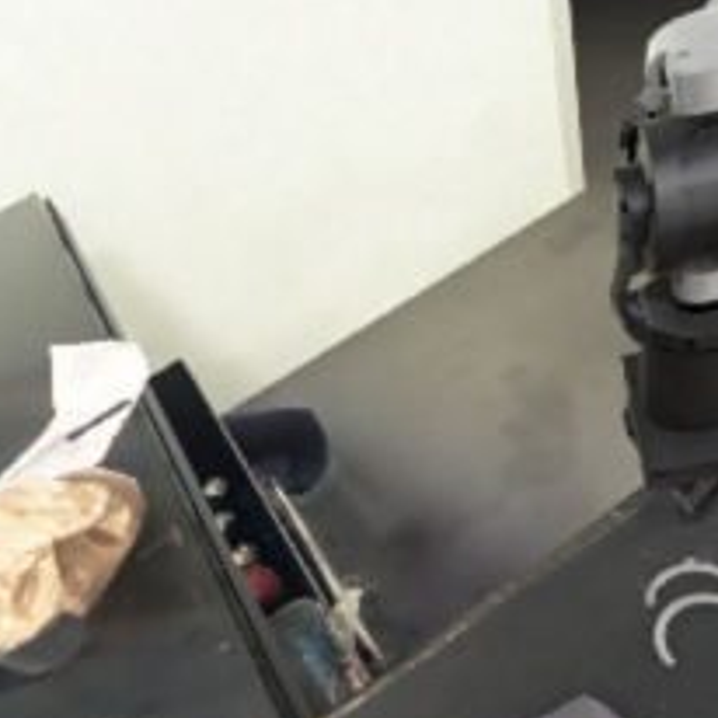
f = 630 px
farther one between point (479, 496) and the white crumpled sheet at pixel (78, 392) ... Point (479, 496)
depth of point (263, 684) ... 47.6 cm
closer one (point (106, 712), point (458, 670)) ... Point (458, 670)
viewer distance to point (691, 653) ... 37.8 cm
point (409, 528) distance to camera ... 198.2 cm
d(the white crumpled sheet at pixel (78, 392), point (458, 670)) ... 75.8 cm
